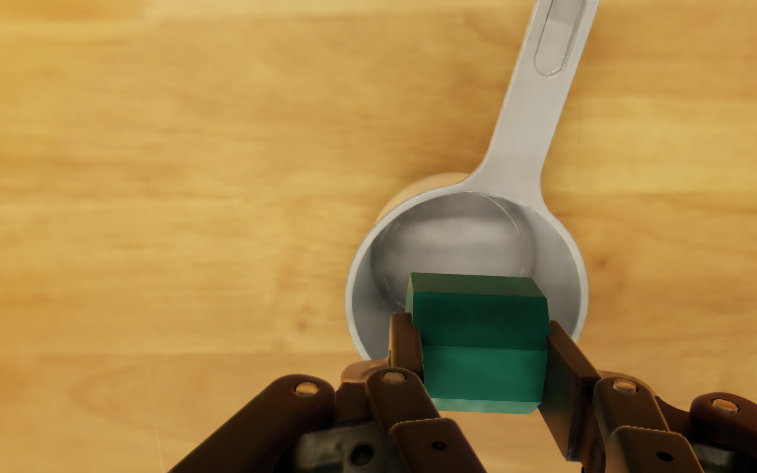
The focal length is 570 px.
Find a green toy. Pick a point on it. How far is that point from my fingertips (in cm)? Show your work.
Where the fingertips would meet: at (471, 344), depth ≈ 17.0 cm
Green toy: at (499, 346), depth ≈ 15.2 cm
Forward = object depth − fingertip depth = 15.2 − 17.0 = -1.8 cm
Right of the fingertips ≈ 0.5 cm
Down from the fingertips ≈ -0.3 cm
Straight-line distance = √(forward² + right² + down²) = √((-1.8)² + 0.5² + (-0.3)²) = 1.9 cm
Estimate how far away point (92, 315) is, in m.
0.275
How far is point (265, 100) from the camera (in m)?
0.244
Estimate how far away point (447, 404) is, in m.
0.161
